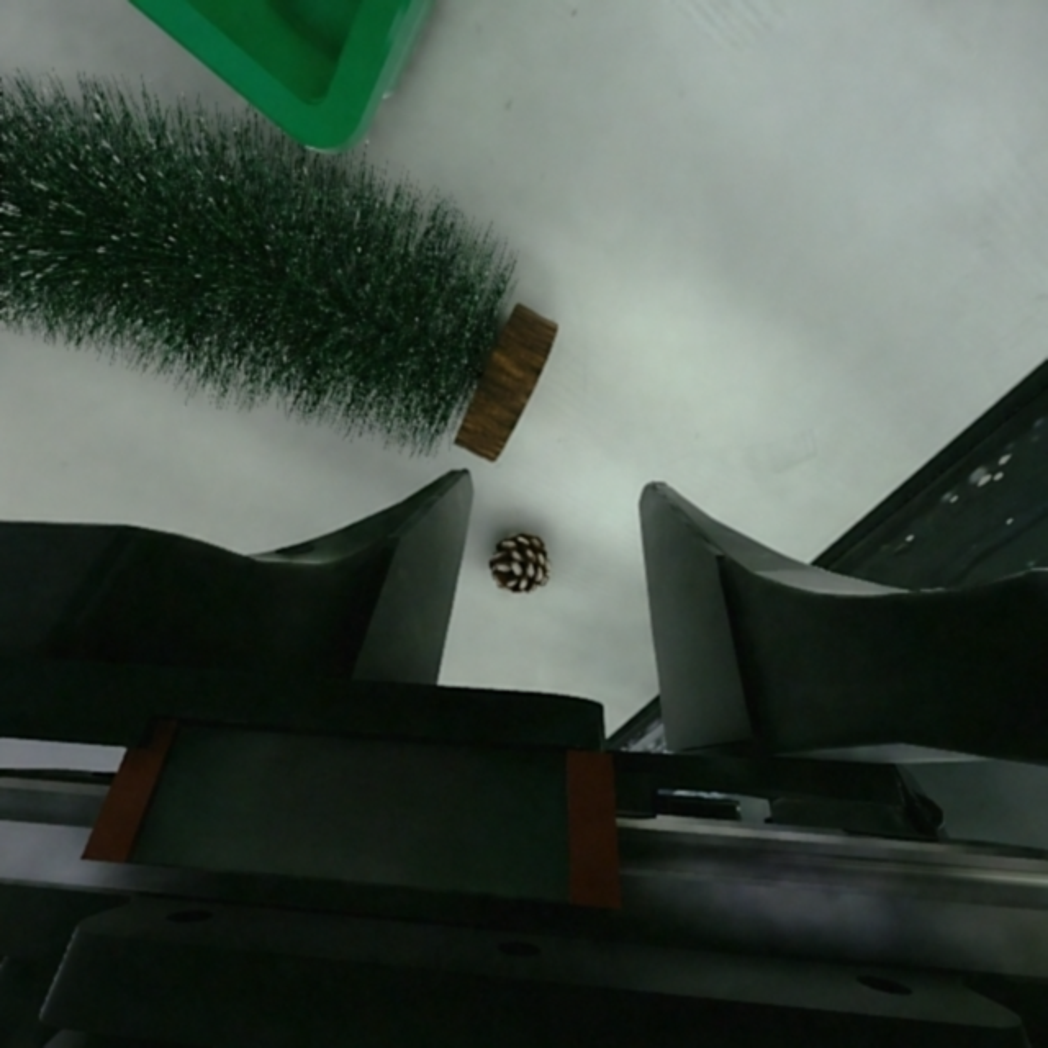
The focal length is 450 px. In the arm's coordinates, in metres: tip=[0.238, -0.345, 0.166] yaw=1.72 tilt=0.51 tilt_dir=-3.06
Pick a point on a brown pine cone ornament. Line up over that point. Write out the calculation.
Brown pine cone ornament: at (521, 554)
Going straight down, the gripper lands at: (548, 370)
Offset right in the picture ≈ -0.015 m
Offset up in the picture ≈ -0.109 m
Picture right, in the arm's axes = (cos(yaw), sin(yaw)) = (cos(1.72), sin(1.72)) = (-0.149, 0.989)
Picture up, in the arm's axes = (-sin(yaw), cos(yaw)) = (-0.989, -0.149)
Move = offset right * picture right + offset up * picture up = -0.015 * (-0.149, 0.989) + (-0.109) * (-0.989, -0.149) = (0.110, 0.001) m
New position = tip + move = (0.238, -0.345) + (0.110, 0.001) = (0.348, -0.344) m
Distance to move = sqrt(0.110^2 + 0.001^2) = 0.110 m
Lined up already (within 0.02 m)? 0.110 >= 0.02, so no
